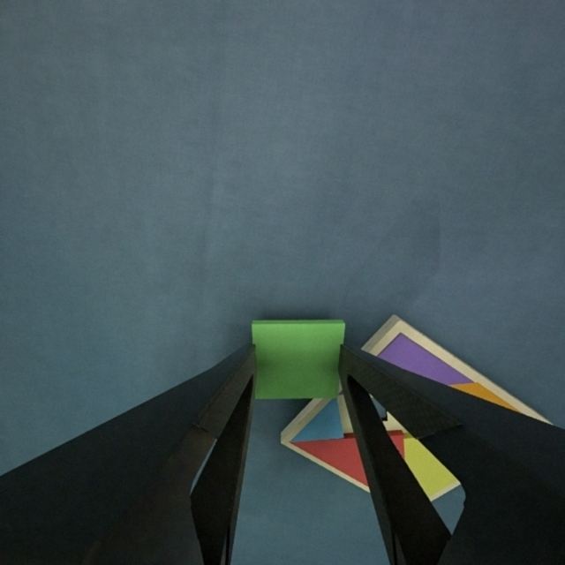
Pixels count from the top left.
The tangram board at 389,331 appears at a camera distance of 111 mm.
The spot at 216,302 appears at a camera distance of 123 mm.
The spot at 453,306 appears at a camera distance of 110 mm.
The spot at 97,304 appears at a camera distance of 131 mm.
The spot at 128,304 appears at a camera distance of 129 mm.
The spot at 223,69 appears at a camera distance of 87 mm.
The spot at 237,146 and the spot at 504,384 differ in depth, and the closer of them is the spot at 237,146.
